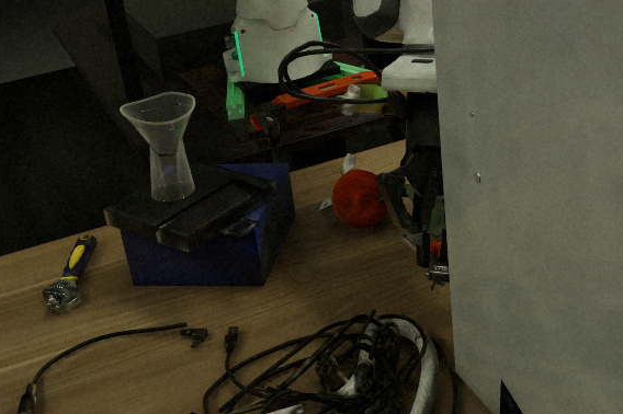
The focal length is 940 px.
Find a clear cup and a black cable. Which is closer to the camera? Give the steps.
Clear cup: pixel (158, 118), depth ≈ 115.7 cm
Black cable: pixel (23, 409), depth ≈ 94.9 cm
Comparison: 94.9 < 115.7
Closer: black cable
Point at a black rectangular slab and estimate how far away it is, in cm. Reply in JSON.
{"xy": [221, 193], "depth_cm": 114.0}
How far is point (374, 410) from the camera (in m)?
0.888
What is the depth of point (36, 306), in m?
1.158
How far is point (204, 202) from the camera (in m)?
1.124
